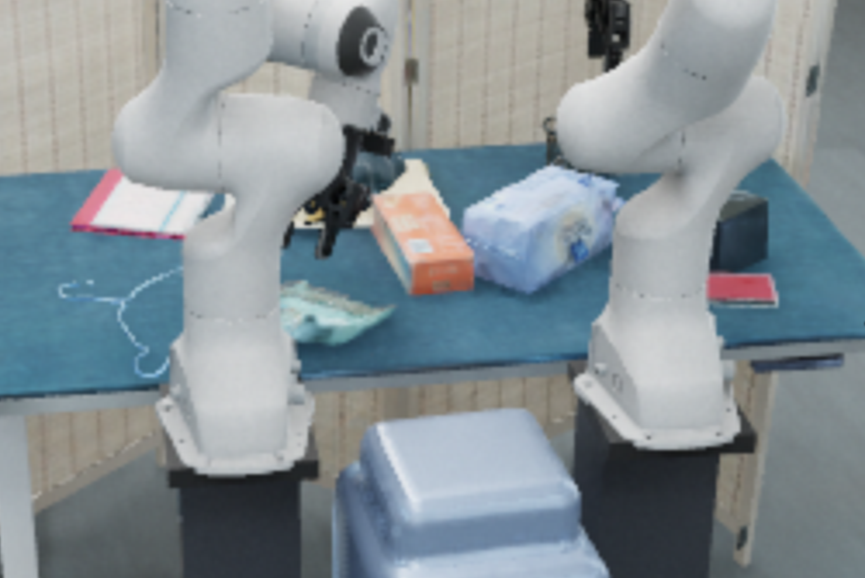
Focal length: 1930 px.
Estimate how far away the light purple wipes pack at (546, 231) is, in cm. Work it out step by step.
True span ~ 13.2 cm
Edges: (521, 183), (567, 269)
Span in the image = sqrt((567 - 521)**2 + (269 - 183)**2) = 98 px
Depth = focal length * true span / span in the image = 1930 * 13.2 / 98 = 260.0 cm
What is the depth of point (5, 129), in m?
3.10
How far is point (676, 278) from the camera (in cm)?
220.0
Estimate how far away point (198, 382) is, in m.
2.17
